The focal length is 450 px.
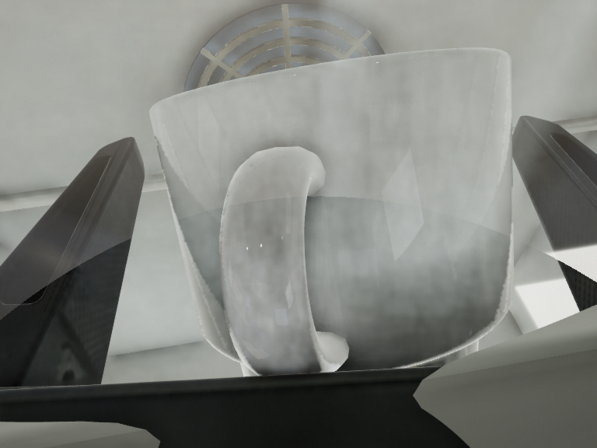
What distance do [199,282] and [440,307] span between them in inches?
1.72

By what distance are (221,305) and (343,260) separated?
0.084 ft

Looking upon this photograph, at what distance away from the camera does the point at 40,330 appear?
0.228ft

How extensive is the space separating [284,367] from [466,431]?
0.04 meters

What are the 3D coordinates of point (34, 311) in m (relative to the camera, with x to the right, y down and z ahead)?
(-0.043, 0.014, 0.072)

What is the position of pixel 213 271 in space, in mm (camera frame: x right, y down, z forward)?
(-15, 8, 79)

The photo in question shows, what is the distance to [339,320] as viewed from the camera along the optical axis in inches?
2.80

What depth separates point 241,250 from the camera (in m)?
0.05

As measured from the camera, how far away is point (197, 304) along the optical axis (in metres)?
0.09

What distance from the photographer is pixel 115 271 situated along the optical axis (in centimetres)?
9.7

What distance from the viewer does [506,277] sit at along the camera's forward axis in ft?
0.27

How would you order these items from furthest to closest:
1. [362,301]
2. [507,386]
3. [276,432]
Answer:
1. [362,301]
2. [276,432]
3. [507,386]

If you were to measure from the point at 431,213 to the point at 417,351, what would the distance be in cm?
2.3

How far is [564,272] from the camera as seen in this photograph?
99 millimetres

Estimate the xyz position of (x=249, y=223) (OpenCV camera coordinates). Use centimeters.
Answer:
(-0.5, 0.0, 4.9)

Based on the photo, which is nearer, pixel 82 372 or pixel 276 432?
pixel 276 432

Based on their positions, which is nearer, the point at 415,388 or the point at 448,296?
the point at 415,388

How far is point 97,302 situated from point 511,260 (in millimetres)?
81

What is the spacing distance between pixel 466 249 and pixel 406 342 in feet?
0.06

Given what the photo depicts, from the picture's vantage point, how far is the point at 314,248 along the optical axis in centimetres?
6.9

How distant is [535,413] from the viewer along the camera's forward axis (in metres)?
0.02

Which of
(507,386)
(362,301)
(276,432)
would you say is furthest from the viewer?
(362,301)
